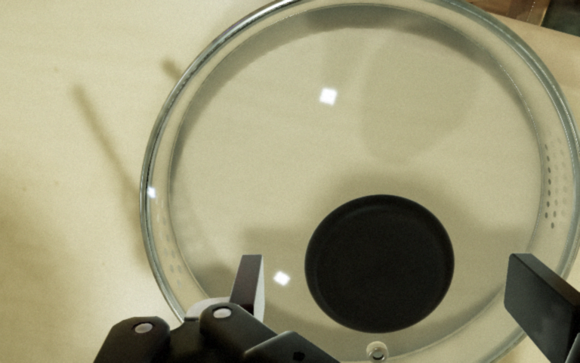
How far into the scene is point [55, 197], counting from the camera? Round it. Tell me briefly.
Somewhere near 24cm.
How far into the scene is point [146, 162], counting from the camera? Round it. Tell me briefly.
Somewhere near 20cm.
How far into the scene is point [115, 46], counting from the camera? Round it. Tell me briefly.
Somewhere near 22cm.
How far into the scene is point [362, 263], counting from the camera? Round it. Tell me briefly.
Somewhere near 16cm.
How far into the scene is point [20, 317], counting from the camera? Round it. Tell me briefly.
Somewhere near 26cm.
How far into the scene is point [214, 47], counting from the camera? Round it. Tell me briefly.
Somewhere near 19cm.
Can you tell if point [191, 308] is more than 9cm away from the camera?
yes
